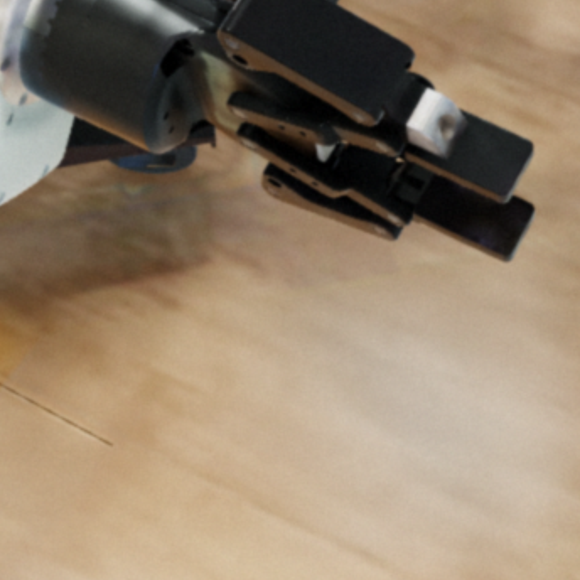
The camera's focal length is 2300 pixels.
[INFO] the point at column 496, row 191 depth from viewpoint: 0.74 m
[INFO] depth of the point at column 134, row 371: 1.76 m
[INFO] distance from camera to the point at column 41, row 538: 1.72 m
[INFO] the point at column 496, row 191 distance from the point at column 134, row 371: 1.04 m
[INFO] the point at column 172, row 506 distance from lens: 1.72 m
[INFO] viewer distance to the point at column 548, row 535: 1.70 m
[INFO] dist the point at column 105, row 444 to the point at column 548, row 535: 0.34 m
